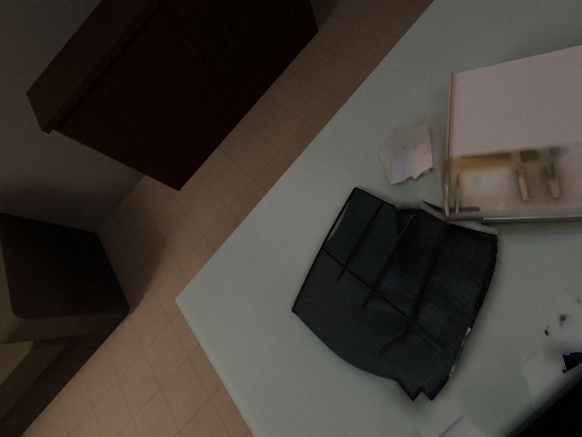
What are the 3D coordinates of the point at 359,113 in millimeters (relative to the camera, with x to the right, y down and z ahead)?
(166, -254, 589)

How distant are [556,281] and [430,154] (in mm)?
289

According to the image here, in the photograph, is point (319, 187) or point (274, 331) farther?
point (319, 187)

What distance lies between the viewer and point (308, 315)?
19.31 inches

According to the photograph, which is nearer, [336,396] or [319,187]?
[336,396]

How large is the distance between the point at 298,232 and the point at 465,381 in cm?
38.3

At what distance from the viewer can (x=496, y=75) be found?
439 mm

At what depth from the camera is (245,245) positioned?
602 millimetres

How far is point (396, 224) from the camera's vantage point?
0.475 meters

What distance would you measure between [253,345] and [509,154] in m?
0.618

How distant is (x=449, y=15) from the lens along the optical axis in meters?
0.576

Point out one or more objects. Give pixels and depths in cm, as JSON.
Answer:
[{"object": "black mesh dust filter", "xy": [387, 273], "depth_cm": 45.0}, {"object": "flat whitish scrap", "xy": [399, 149], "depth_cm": 52.6}]

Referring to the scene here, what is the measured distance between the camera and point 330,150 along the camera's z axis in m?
0.589

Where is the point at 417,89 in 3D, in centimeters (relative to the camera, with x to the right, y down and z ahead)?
(28.7, -29.2, 55.2)

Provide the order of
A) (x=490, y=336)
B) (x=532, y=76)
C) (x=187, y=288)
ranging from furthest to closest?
(x=187, y=288), (x=532, y=76), (x=490, y=336)

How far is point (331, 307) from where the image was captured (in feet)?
1.546

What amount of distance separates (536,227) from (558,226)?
29 millimetres

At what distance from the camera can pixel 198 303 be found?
603mm
